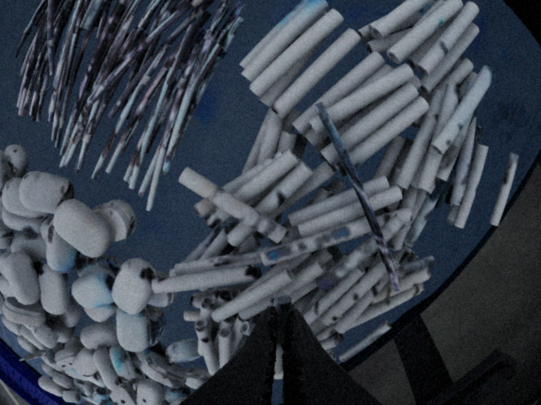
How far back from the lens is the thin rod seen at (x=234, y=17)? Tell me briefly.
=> Roughly 88 mm.
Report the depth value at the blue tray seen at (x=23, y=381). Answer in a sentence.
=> I'd say 287 mm.
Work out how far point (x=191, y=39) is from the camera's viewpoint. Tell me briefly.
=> Estimated at 89 mm.
